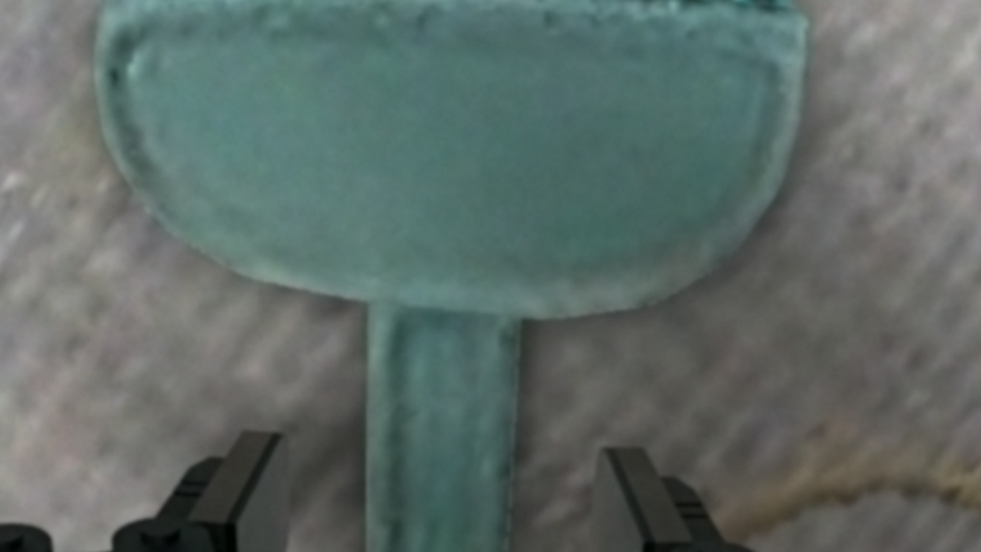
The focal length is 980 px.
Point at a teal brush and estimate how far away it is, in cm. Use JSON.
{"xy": [311, 123], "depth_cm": 15.8}
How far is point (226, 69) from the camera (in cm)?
15.7
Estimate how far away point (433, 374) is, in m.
0.16
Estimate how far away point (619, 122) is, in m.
0.16
